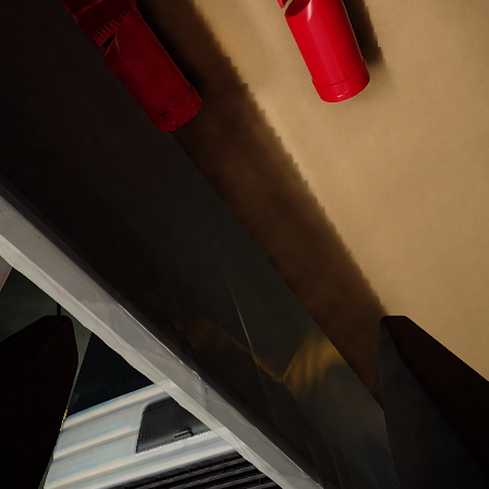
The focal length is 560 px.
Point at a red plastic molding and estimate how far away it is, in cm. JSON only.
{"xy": [327, 39], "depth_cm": 24.2}
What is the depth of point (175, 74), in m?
0.263
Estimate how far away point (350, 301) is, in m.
0.396
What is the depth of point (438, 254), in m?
0.366
